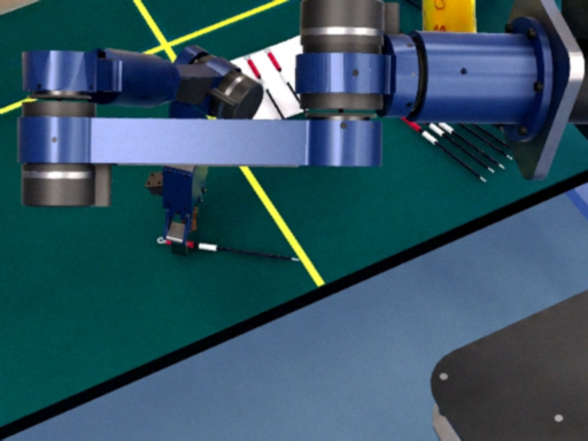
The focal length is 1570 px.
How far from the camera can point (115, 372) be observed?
6.746 ft

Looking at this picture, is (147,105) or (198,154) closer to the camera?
(198,154)

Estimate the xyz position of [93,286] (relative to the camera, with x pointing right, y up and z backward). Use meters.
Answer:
(-0.275, -0.091, -2.156)

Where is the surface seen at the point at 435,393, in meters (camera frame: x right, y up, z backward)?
(0.219, -0.267, -2.421)

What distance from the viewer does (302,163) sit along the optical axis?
5.116 ft

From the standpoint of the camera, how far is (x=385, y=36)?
1587 mm

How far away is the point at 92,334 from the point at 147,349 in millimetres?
82

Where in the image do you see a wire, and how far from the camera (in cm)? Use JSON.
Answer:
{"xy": [275, 256], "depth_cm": 215.3}

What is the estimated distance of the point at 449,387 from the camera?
2425mm

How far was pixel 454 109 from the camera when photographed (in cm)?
158.4

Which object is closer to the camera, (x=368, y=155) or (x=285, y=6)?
(x=368, y=155)

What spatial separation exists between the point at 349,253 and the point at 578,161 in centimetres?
35.8

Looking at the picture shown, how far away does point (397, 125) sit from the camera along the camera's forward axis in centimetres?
230.1

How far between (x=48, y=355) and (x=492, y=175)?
0.667m

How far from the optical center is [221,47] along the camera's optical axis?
244.8 centimetres

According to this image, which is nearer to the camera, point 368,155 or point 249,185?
point 368,155

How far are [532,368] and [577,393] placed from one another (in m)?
0.081

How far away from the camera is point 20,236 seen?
2.230m
